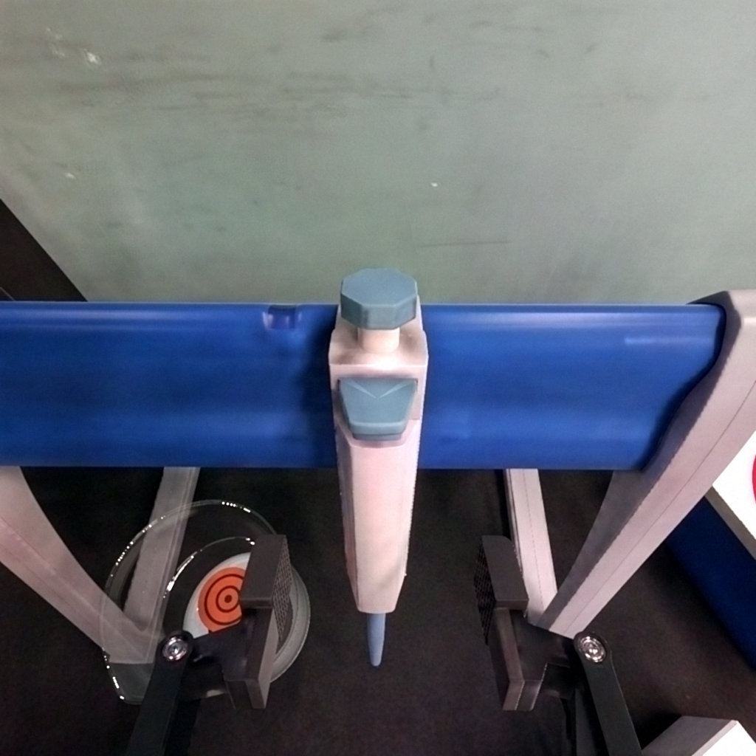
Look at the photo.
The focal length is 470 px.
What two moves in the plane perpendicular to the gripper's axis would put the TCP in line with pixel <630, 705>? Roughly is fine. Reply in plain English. To center pixel <630, 705> on the tool axis, the gripper moves 16 centimetres right and 23 centimetres down.
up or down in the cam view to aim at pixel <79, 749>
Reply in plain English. To aim directly at pixel <79, 749>, the end effector must shift, in its own camera frame, down.
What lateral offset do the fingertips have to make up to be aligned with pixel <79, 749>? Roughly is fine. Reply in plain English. The left/right gap between the gripper fingers and pixel <79, 749> measures 19 centimetres left.
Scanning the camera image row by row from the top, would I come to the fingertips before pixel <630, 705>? Yes.
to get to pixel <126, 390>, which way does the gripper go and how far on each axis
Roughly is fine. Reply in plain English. For the tool tip to get to pixel <126, 390>, move it 8 centimetres left, 2 centimetres up and 5 centimetres forward.
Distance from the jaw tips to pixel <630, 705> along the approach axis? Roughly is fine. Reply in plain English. In the gripper's forward direction, the gap from the tips to pixel <630, 705> measures 7 centimetres.
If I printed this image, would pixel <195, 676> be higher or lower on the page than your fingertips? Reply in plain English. Pixel <195, 676> is lower in the image.
